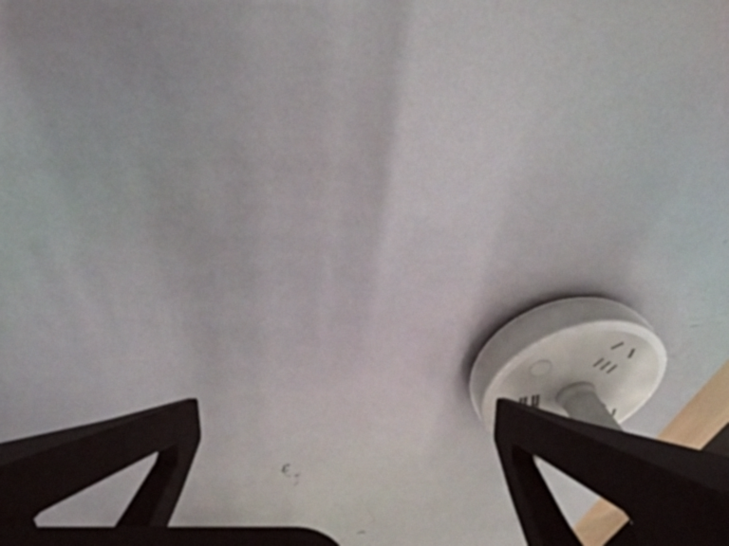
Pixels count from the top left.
Query: Say how the jaws should travel, in their own frame, to arrive at the surface at [259, 506]. In centimetres, please. Use a full sentence.
Result: The hand-frame displacement from the fingertips to the surface at [259, 506] is 8.3 centimeters left, 19.7 centimeters down and 17.9 centimeters forward.
Query: How far should the hand move laterally to line up with the surface at [510, 331]? In centimetres, please. Use a full sentence.
Result: Seen from the wrist camera, the surface at [510, 331] is offset from the fingertips by 9.2 centimeters right.
Query: How should the TCP move, along its own three axes, to reach the surface at [474, 439]? In centimetres, please. Use a full sentence.
Result: Relative to the jaws and in their own frame, the surface at [474, 439] is 9.2 centimeters right, 13.0 centimeters down and 17.4 centimeters forward.
Query: Along the gripper's pointing direction, how far is the fingertip plane from the surface at [510, 331]? In centimetres, please. Use a full sentence.
Result: The axial distance from the jaws to the surface at [510, 331] is 11.7 centimeters.
